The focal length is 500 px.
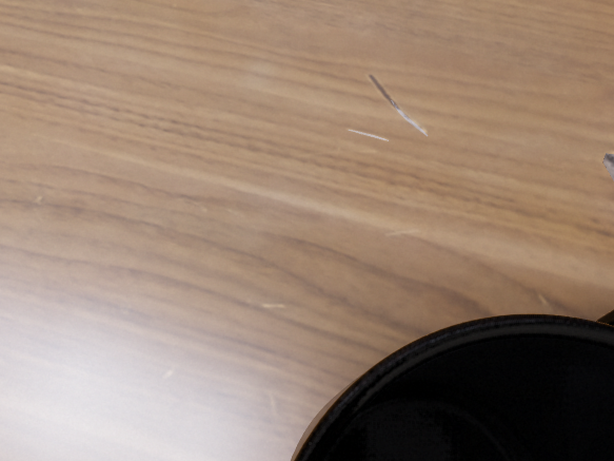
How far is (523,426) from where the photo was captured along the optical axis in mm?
158

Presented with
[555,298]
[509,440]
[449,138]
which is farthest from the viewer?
[449,138]

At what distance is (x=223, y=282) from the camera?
0.197 metres

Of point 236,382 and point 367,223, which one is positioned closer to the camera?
point 236,382

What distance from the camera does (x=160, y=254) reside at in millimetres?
201

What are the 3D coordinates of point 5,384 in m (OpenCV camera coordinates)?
(-0.112, 0.057, 0.183)

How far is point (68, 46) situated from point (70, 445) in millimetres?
176

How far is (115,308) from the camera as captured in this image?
193mm

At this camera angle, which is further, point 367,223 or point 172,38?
point 172,38

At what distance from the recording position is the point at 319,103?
8.92 inches

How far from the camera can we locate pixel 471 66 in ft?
0.767

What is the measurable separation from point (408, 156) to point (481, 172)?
3.2 centimetres

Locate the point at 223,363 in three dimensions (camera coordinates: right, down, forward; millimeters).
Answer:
(-31, 50, 186)

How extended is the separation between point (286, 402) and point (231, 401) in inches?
0.81

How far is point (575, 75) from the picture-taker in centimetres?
23.2

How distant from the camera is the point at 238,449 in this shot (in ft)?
0.576

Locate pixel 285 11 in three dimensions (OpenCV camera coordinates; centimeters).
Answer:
(-1.0, -10.5, 24.5)

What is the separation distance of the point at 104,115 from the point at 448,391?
18.3 cm

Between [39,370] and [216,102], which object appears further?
[216,102]

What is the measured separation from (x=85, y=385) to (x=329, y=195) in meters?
0.119

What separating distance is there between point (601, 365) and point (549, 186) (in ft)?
0.449

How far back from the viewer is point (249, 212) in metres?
0.208

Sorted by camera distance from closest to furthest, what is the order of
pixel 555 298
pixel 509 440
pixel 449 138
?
pixel 509 440 < pixel 555 298 < pixel 449 138
